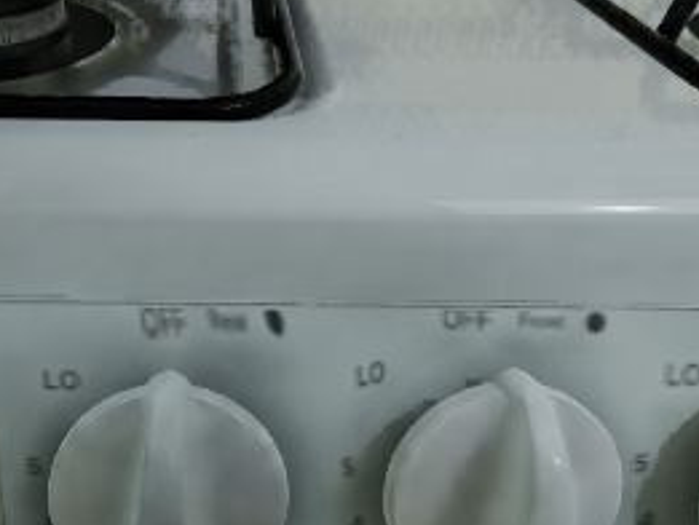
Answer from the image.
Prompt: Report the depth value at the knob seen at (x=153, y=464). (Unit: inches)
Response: 4.5

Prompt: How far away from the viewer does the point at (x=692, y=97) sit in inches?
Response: 7.3

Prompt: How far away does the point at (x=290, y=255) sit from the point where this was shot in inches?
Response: 5.5

